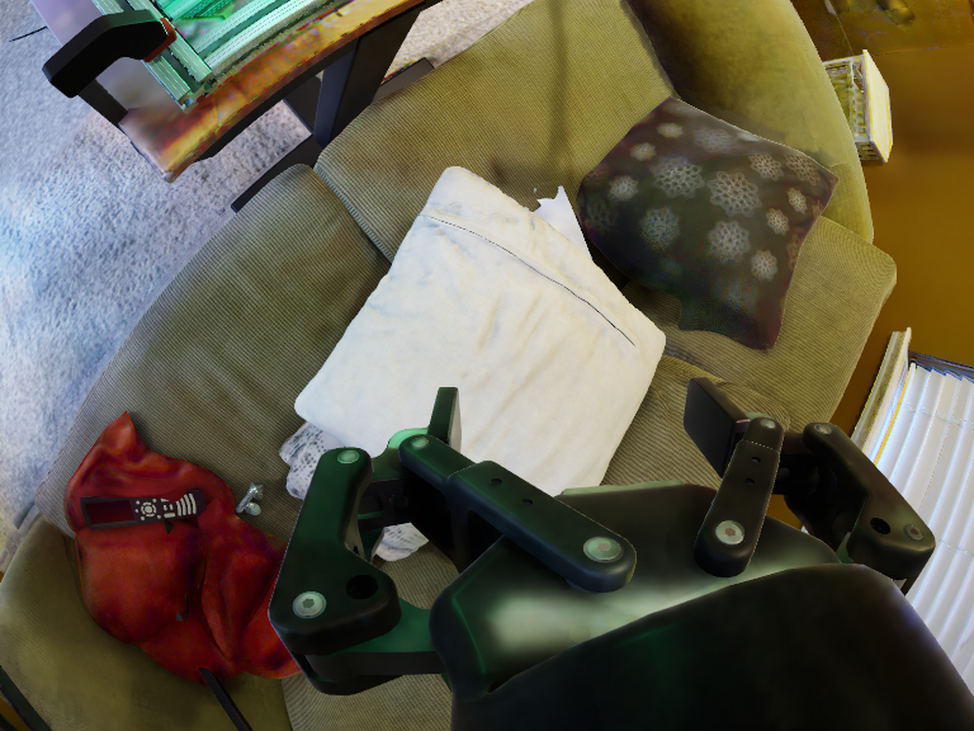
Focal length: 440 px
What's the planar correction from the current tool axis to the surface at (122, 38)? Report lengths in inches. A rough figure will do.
11 inches to the left; 9 inches up

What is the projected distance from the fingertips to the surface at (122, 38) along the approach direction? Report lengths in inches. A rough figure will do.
3 inches

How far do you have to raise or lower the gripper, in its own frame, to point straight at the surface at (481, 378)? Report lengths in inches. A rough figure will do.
5 inches down

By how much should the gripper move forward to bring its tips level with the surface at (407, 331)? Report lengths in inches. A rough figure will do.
13 inches

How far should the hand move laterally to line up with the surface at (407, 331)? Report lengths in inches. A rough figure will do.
5 inches to the left

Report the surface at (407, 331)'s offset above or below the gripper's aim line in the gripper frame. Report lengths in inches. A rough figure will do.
3 inches down

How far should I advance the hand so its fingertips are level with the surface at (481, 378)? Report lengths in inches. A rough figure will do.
12 inches

